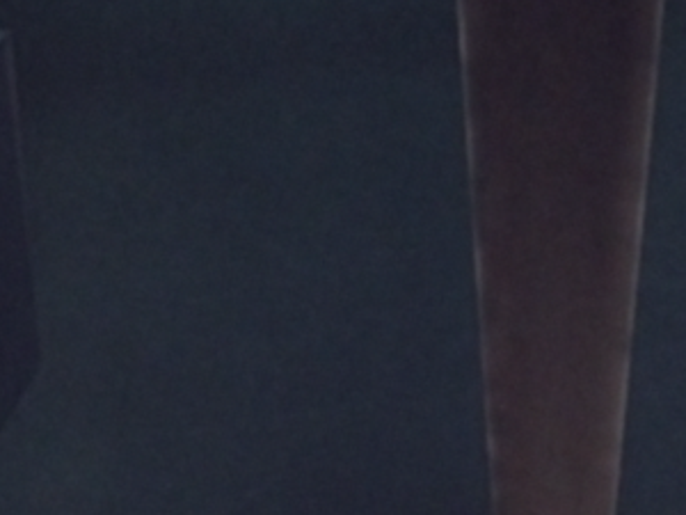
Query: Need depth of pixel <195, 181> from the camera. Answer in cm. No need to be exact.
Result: 24 cm
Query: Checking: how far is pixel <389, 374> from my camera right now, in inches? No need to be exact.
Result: 9 in
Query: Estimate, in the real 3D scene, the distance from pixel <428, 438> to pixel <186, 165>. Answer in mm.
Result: 52 mm
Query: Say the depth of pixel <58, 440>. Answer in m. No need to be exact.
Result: 0.22 m
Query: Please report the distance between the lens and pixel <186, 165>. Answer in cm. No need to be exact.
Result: 24 cm
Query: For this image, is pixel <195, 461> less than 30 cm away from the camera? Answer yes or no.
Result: yes
